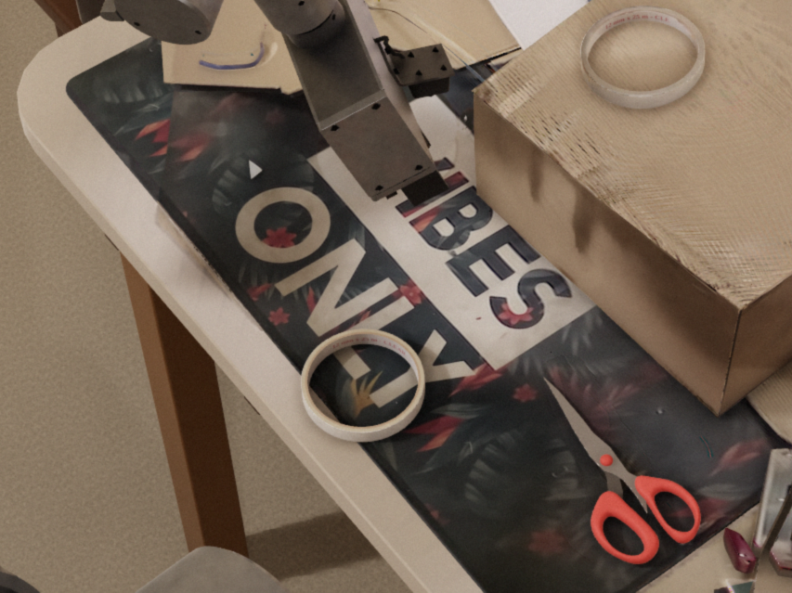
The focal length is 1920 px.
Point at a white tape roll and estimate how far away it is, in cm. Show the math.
Location: (330, 346)
Edge pixels: (300, 385), (425, 385)
Size in the image = 425 - 300 = 125 px
Real size ~ 8.4 cm
Depth = focal length * real size / size in the image = 1920 * 8.4 / 125 = 129.0 cm
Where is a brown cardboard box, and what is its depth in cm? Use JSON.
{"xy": [720, 283], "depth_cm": 120.2}
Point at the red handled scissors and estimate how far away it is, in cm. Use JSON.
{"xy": [614, 475], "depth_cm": 126.1}
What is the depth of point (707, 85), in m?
1.294
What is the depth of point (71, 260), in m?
2.311
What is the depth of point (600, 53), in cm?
132.4
